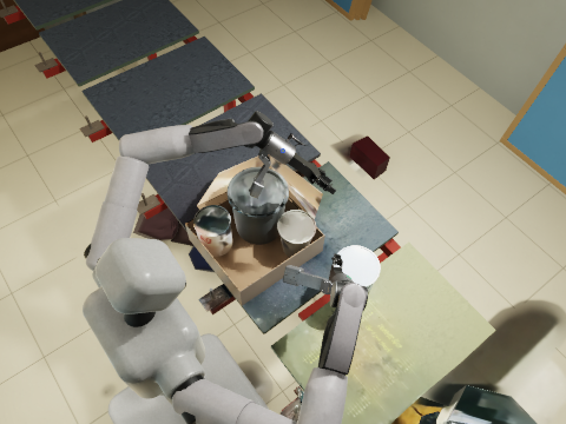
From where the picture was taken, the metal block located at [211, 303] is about 1.63 metres away.
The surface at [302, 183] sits 1.78 metres from the camera.
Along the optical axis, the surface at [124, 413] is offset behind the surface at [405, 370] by 0.50 metres.
